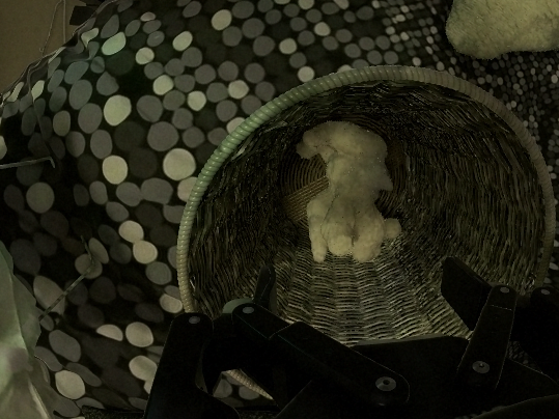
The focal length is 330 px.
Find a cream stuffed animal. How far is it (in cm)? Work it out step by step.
Pixel: (344, 154)
Edges: (338, 121), (360, 262)
Apparent size = sqrt((360 - 338)**2 + (262 - 121)**2) = 143 px
Real size ~ 17.2 cm
Depth = focal length * real size / apparent size = 330 * 17.2 / 143 = 39.7 cm
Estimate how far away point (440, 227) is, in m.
0.35
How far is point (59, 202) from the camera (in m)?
0.45
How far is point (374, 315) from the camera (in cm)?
35.2
